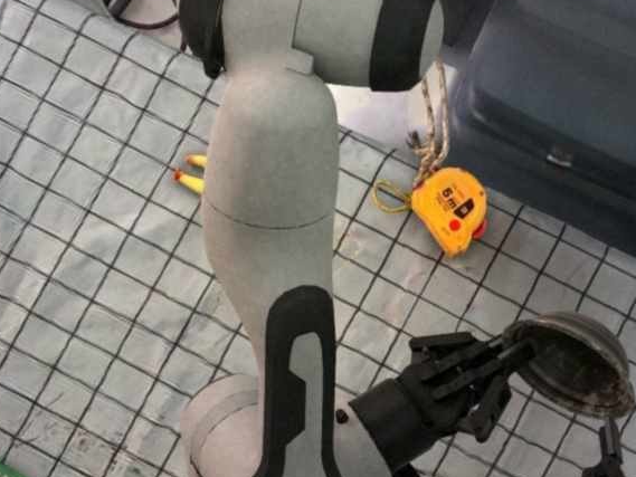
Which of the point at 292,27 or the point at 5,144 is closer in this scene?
the point at 292,27

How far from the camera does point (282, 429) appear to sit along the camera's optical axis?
2.37m

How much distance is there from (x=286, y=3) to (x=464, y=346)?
446 millimetres

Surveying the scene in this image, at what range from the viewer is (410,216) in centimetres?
284.4

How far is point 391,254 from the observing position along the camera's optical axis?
284.2 cm

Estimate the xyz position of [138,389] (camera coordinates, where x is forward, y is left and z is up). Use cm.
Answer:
(283.7, 17.7, -14.9)

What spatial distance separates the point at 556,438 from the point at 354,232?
28.3cm

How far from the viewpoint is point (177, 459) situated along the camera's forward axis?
9.260 ft

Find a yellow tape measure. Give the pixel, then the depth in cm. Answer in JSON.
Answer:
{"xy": [446, 213], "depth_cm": 280.8}

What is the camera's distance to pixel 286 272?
2333 millimetres

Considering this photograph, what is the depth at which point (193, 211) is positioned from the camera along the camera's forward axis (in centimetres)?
286.2

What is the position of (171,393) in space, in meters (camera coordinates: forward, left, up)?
(2.833, 0.144, -0.153)

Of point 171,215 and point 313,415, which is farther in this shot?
point 171,215

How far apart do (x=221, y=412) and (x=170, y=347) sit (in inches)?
14.94

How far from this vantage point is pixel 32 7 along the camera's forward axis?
114.52 inches

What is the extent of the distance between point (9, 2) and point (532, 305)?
61.1 centimetres

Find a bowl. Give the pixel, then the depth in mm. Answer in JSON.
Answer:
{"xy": [591, 383], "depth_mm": 2609}

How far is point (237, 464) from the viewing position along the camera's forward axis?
242.8 cm
